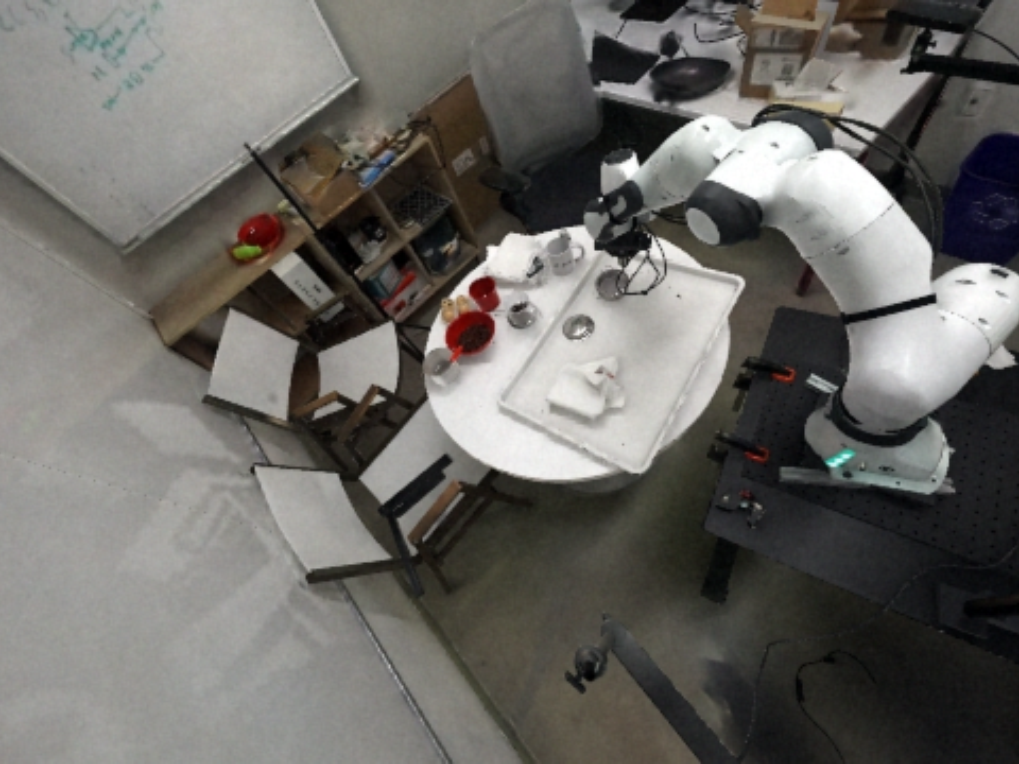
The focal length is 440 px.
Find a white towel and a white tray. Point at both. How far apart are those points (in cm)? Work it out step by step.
White towel: pixel (595, 397), depth: about 112.9 cm
White tray: pixel (684, 317), depth: about 123.3 cm
Gap in the image plane: about 34.9 cm
Depth gap = 123.3 - 112.9 = 10.4 cm
Straight-line distance = sqrt(gap in the image plane^2 + depth gap^2) = sqrt(34.9^2 + 10.4^2) = 36.4 cm
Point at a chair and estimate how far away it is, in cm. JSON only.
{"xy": [315, 518], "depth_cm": 133.6}
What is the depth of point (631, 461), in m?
1.07
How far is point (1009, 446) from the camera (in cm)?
81.1
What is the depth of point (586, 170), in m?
1.97
